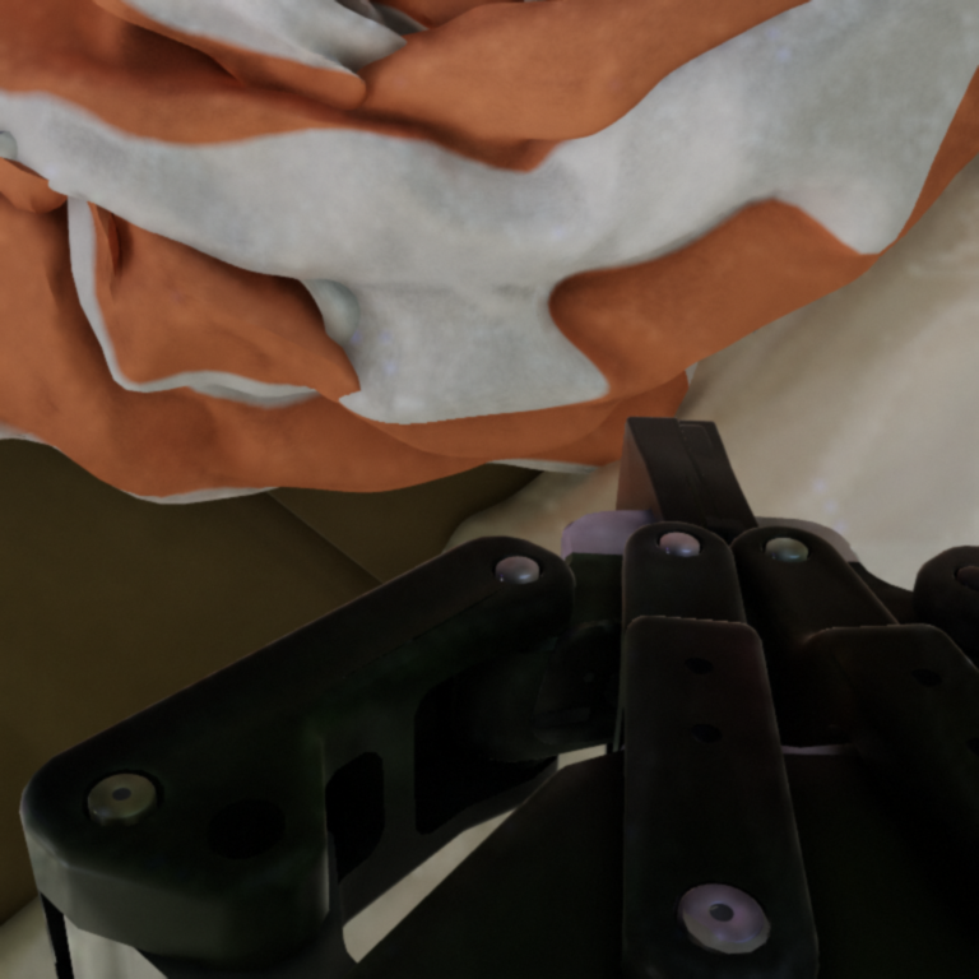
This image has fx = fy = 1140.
* **left or right from the jaws to the point at (8, 300):** Left.
* **range to the point at (8, 300):** 43.5 centimetres.
* **end effector tip to the point at (384, 228) distance:** 21.9 centimetres.
* **the point at (462, 464) lateral displacement from the jaws:** 3.6 centimetres left.
* **jaw tips to the point at (462, 464) forward along the gripper's pointing direction:** 32.3 centimetres.
